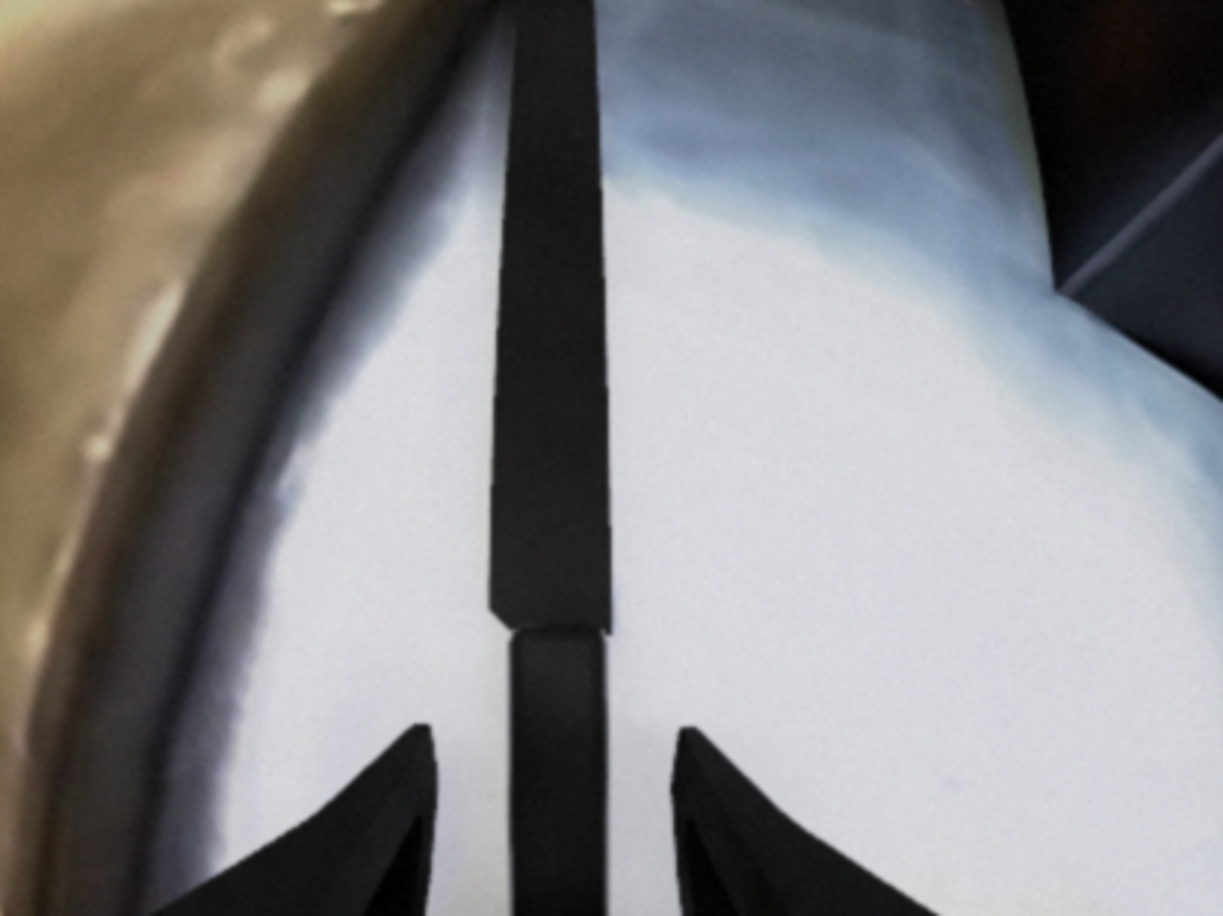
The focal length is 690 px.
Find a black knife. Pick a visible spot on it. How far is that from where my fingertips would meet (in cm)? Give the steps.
Where the fingertips would meet: pixel (554, 755), depth: about 10.8 cm
Black knife: pixel (568, 500), depth: about 13.7 cm
Forward = object depth - fingertip depth = 13.7 - 10.8 = 2.9 cm
Right of the fingertips: about 0.2 cm
Down from the fingertips: about -4.2 cm
Straight-line distance = sqrt(forward^2 + right^2 + down^2) = sqrt(2.9^2 + 0.2^2 + (-4.2)^2) = 5.1 cm
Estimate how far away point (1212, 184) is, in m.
0.097
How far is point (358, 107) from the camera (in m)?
0.131
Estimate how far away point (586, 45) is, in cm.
17.0
